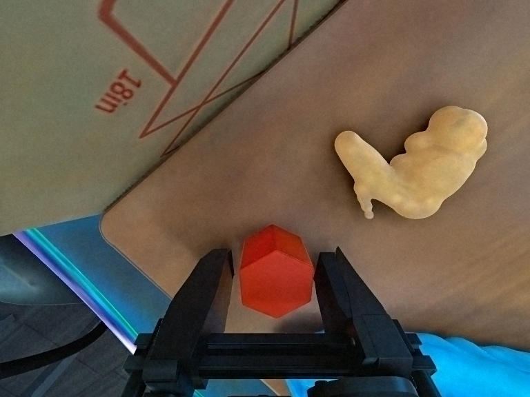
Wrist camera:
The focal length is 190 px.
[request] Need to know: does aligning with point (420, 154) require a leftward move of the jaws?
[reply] No
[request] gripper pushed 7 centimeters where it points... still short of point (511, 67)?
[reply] No
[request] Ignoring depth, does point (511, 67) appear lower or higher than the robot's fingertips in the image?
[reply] Point (511, 67) is higher in the image.
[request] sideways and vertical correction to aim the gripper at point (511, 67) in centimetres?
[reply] Adjust 11 centimeters to the right and 9 centimeters up.
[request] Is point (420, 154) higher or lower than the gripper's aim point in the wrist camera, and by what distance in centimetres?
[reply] That's 6 centimeters up, gripper frame.
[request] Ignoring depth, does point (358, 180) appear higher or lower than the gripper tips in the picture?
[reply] Point (358, 180) is higher in the picture.
